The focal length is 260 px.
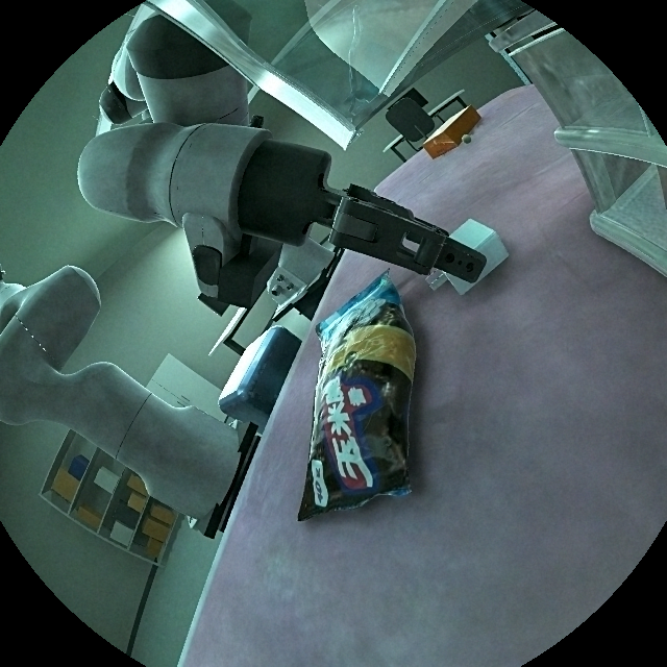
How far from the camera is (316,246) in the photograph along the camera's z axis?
1.942 ft

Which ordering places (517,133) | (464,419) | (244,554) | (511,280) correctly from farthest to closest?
(517,133) → (244,554) → (511,280) → (464,419)

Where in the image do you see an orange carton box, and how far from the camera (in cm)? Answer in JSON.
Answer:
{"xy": [437, 147], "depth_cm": 49.5}

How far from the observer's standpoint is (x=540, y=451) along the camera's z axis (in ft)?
0.26

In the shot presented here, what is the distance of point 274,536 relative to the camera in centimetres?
16.5

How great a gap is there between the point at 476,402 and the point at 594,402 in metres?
0.06

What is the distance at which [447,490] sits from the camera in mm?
103

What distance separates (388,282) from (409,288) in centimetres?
3.4

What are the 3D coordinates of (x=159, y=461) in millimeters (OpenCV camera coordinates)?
(-205, 151, 238)

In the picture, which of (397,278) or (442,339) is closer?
(442,339)

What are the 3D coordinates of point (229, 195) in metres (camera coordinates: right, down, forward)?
(-0.062, -0.082, 0.134)

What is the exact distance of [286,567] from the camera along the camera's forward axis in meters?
0.13

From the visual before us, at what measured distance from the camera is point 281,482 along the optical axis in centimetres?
21.0

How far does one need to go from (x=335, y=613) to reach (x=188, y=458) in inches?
9.67

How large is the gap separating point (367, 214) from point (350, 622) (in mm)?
211

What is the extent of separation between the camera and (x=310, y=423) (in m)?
0.24

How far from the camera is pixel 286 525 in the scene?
165mm

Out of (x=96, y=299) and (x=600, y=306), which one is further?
(x=96, y=299)
